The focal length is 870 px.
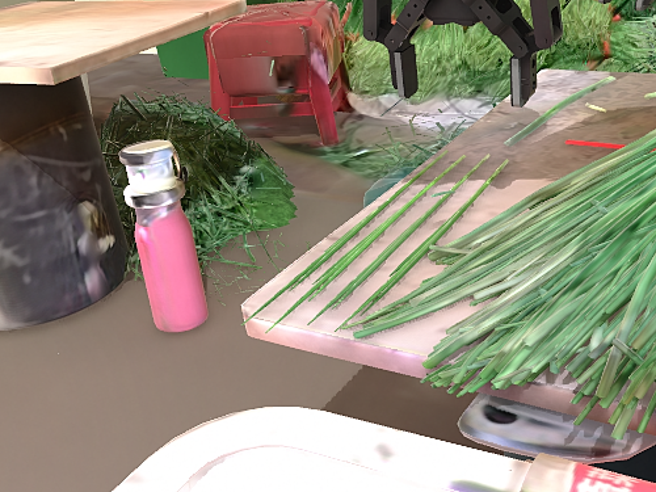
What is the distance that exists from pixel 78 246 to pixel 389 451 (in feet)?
3.14

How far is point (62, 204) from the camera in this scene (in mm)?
1200

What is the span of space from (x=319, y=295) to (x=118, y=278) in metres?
0.78

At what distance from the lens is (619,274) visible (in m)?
0.51

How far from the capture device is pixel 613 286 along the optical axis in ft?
1.65

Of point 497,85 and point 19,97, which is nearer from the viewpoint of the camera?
point 19,97

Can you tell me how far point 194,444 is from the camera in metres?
0.38

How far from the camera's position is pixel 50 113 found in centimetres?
116.3

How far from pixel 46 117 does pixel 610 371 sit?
3.005 ft

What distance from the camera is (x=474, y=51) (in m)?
1.85

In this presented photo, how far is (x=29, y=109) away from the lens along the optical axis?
1139 millimetres

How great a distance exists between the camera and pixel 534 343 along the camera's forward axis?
1.573 feet

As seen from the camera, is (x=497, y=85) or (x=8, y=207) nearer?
(x=8, y=207)

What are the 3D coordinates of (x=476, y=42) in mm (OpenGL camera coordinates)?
(323, 442, -1877)

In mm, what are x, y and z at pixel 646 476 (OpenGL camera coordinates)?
(216, -157, -580)

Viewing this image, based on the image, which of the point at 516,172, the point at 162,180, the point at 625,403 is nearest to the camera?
the point at 625,403

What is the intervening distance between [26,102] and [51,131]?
0.169 ft
